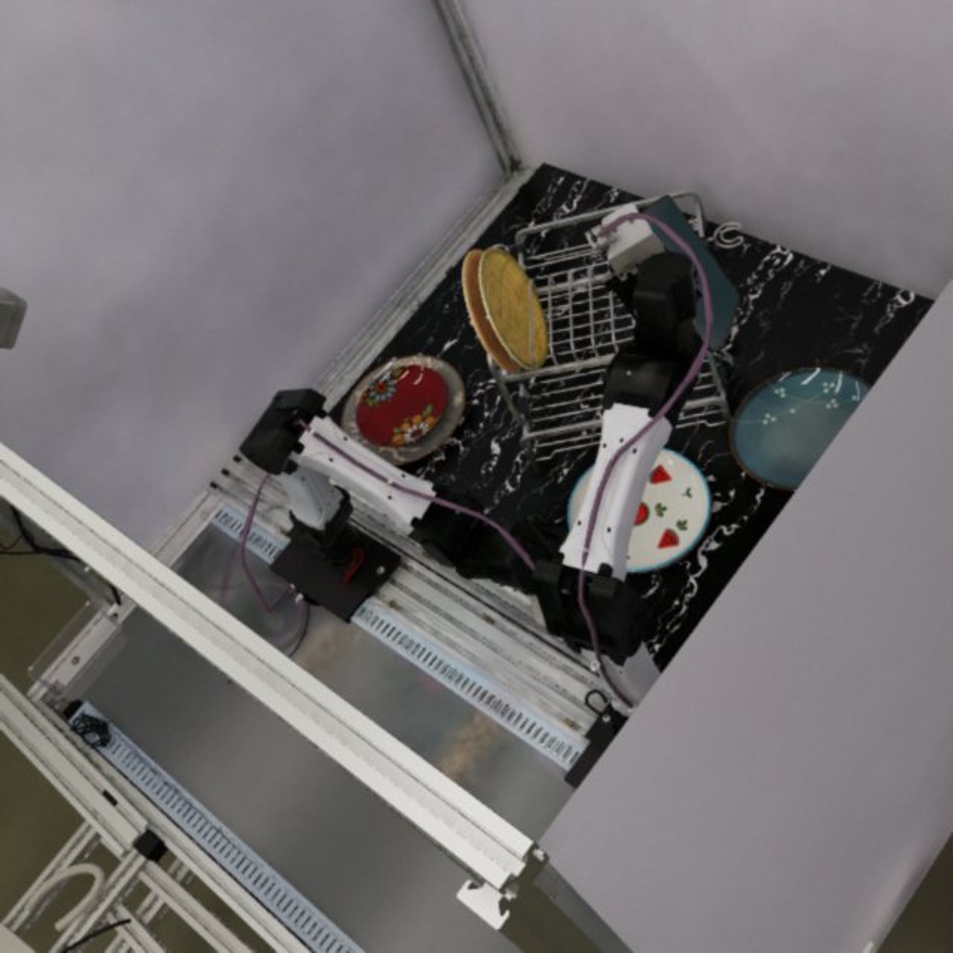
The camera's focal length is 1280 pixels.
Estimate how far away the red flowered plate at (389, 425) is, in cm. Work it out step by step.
Actual size ≈ 16.1 cm
Edges: (357, 428), (446, 384)
Size in pixels = √((446 − 357)² + (428 − 384)²) = 99 px
Depth = focal length × actual size / size in pixels = 1280 × 16.1 / 99 = 208.2 cm
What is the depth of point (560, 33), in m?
1.989
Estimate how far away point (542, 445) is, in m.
1.924
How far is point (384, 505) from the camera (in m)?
1.591
